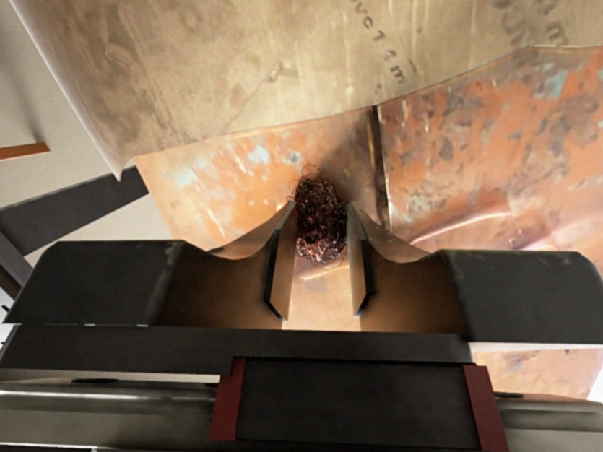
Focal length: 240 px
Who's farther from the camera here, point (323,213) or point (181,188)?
Between point (323,213) and point (181,188), the object deeper in the scene is point (181,188).
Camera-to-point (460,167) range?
Seen from the camera, point (460,167) lies at a depth of 14.6 centimeters.
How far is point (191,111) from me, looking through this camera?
The estimated depth of point (191,111) from the camera is 14.5 centimeters.
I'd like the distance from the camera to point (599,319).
The depth of point (599,319) is 2.6 centimeters.
